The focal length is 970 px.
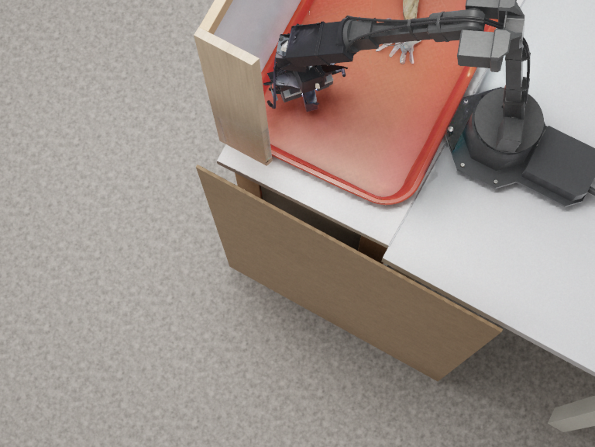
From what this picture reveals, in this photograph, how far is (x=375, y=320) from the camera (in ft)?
6.195

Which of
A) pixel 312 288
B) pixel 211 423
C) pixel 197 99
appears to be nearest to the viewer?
pixel 312 288

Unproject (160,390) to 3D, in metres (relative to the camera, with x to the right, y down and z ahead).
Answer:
(-0.303, 0.370, 2.151)

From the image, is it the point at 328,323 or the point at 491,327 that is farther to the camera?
the point at 328,323

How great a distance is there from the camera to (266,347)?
7.135 feet

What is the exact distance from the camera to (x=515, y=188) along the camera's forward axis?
1498 mm

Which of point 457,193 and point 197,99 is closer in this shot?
point 457,193

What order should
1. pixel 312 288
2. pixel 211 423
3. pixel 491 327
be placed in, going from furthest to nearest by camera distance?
pixel 211 423, pixel 312 288, pixel 491 327

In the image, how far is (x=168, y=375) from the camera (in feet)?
7.086

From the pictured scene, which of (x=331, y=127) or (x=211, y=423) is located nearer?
(x=331, y=127)

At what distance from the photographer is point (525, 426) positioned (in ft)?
6.974

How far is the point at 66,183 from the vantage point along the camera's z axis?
89.67 inches

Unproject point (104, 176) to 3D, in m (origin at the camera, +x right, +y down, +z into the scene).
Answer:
(-0.454, -0.110, 2.282)

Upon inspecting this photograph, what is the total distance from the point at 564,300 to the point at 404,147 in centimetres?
33.4

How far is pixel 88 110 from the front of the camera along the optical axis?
232.5 cm

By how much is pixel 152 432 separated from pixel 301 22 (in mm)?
1017

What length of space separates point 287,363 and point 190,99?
2.207 feet

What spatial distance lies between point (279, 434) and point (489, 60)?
120.1cm

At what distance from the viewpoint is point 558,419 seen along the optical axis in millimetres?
2041

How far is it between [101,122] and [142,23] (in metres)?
0.272

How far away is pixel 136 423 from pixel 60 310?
311 millimetres

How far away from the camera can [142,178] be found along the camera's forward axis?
7.478ft

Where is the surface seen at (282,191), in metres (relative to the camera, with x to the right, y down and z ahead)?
(-0.023, -0.050, 1.496)
